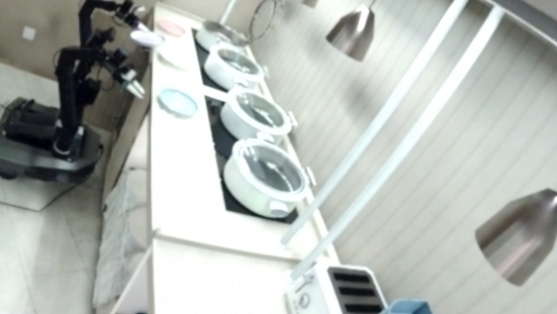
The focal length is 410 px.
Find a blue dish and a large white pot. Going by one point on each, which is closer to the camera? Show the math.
Blue dish: at (177, 102), depth ≈ 189.8 cm
Large white pot: at (282, 177), depth ≈ 152.3 cm
Depths: 152.3 < 189.8
Closer to the camera: large white pot
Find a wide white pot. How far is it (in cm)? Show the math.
Pixel: (269, 120)
Edge pixels: (225, 105), (284, 134)
Size in pixels = √((284 - 225)² + (134 - 105)²) = 66 px
Real size ≈ 30.7 cm
Distance from the camera = focal length × real size / size in pixels = 410 × 30.7 / 66 = 190.7 cm
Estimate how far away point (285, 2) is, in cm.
262.0
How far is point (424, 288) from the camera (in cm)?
104.7
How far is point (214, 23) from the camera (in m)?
2.780
